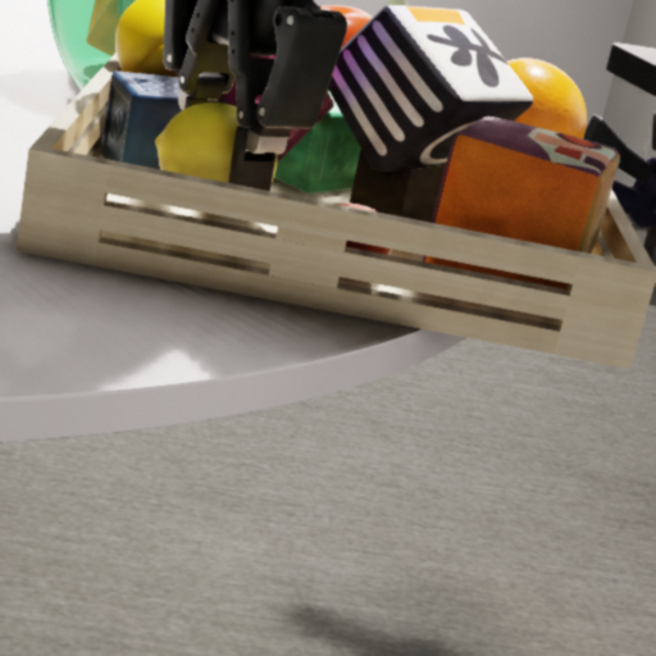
Query: What's the distance to the wooden tray @ (227,232) from the camera position? Round it.
Result: 70 cm.
Query: Give the depth of the spot at (447,510) relative to the camera. Round it.
Result: 218 cm.
Query: Which is at a greater distance from the camera, the spot at (391,456) or the spot at (361,297)?
Result: The spot at (391,456).
Query: is the camera less than 60 cm away from the spot at (461,115)
Result: No.
Query: Give an estimate of the distance between the wooden tray @ (227,232) and the spot at (301,82). Round it.
Result: 8 cm.
Query: Distance of the spot at (593,299) relative to the spot at (391,456)? Round it.
Result: 163 cm.
